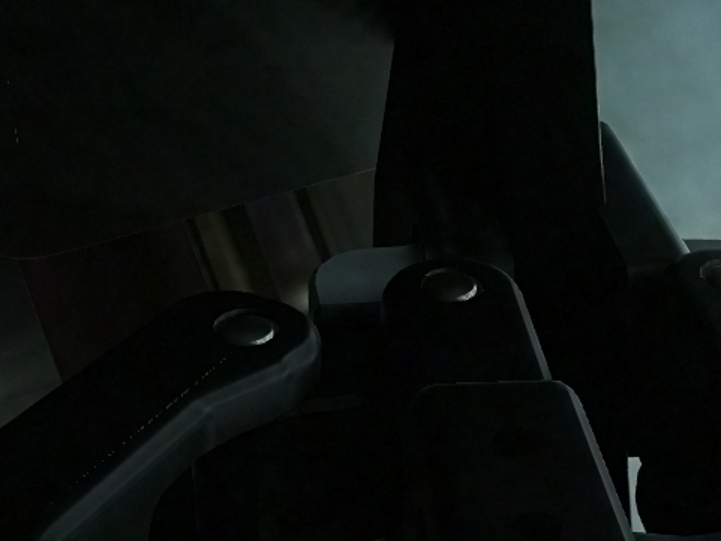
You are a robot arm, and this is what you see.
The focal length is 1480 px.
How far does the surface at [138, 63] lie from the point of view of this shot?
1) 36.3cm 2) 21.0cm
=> 2
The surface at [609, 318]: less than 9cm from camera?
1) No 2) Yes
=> 1
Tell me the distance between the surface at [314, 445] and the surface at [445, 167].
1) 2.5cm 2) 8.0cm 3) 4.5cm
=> 3
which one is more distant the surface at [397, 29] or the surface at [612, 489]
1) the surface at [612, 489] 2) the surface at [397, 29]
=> 2
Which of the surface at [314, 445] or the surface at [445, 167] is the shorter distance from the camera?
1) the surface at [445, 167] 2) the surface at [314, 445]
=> 2
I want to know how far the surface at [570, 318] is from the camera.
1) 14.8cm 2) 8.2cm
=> 1
